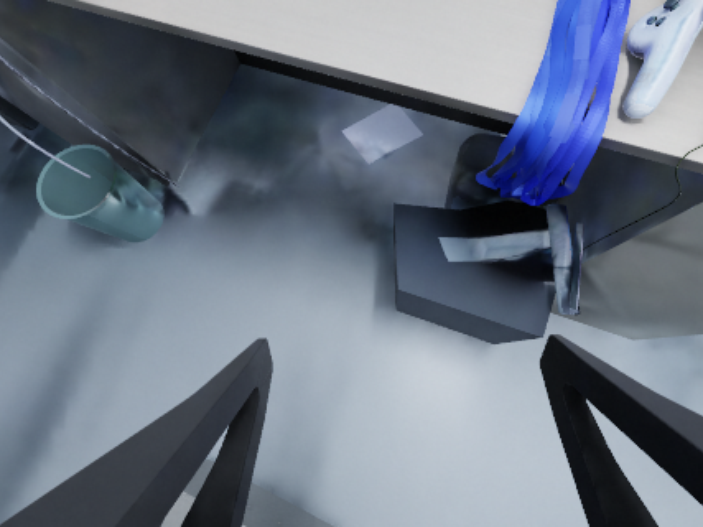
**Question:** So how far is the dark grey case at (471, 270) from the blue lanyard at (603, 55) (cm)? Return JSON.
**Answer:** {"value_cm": 43.6}

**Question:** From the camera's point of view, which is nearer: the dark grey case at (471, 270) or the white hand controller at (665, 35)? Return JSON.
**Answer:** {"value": "white hand controller"}

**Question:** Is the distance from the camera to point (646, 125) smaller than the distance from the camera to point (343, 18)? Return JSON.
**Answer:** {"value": true}

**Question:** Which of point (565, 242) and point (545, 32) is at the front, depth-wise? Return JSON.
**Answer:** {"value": "point (545, 32)"}

